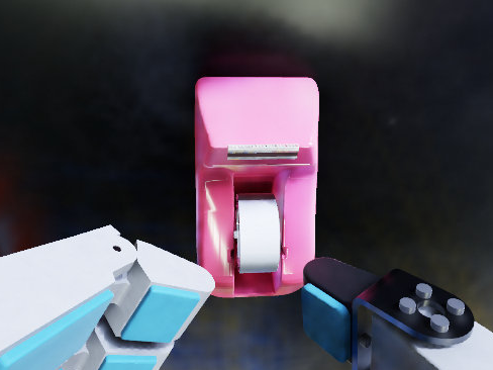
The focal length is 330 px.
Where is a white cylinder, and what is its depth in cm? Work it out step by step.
Pixel: (255, 214)
Opposite edges: (257, 193), (257, 272)
Span in the image = 272 - 193 = 79 px
True span ~ 3.4 cm
Depth = focal length * true span / span in the image = 330 * 3.4 / 79 = 14.2 cm
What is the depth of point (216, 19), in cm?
11.9
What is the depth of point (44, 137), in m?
0.146
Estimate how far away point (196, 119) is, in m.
0.131
